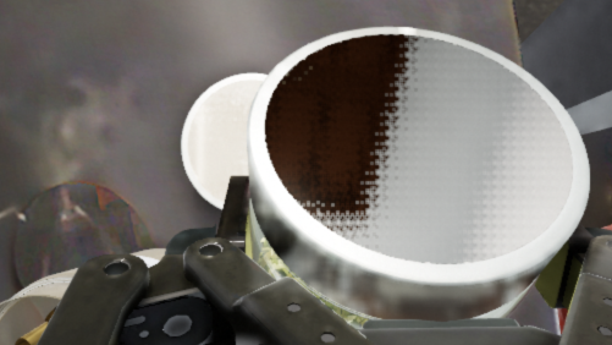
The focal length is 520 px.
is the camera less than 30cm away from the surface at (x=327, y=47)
Yes
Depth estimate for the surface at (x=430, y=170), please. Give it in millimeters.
About 111mm from the camera.
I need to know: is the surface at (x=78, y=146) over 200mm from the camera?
Yes
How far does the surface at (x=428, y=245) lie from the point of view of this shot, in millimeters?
99mm, roughly.
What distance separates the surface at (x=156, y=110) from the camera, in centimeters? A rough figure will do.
About 31cm.
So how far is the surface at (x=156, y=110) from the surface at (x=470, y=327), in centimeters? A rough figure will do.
They're about 25cm apart.
